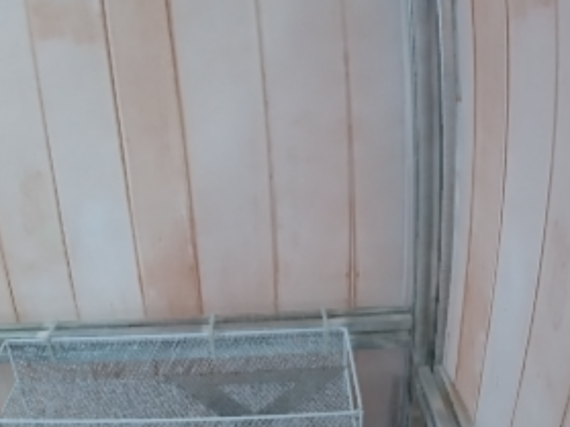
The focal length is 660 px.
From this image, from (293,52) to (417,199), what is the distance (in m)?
0.162

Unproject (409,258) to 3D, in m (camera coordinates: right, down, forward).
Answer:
(0.113, 0.039, 0.592)

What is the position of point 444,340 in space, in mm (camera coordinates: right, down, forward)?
(148, 113, 591)

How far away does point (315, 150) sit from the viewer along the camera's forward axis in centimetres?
56.5

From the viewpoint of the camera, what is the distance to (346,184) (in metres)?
0.574

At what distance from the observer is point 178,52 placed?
539mm

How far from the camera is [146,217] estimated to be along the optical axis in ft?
1.921

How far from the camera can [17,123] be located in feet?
1.822

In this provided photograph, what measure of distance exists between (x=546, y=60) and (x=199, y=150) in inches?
11.97

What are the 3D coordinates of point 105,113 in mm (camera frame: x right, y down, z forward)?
(-154, -88, 555)

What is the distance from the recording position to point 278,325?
58.2 cm

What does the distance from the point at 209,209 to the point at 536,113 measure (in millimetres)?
299

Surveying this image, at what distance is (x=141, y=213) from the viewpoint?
58.4cm

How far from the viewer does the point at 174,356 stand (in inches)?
23.01

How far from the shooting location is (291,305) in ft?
2.012
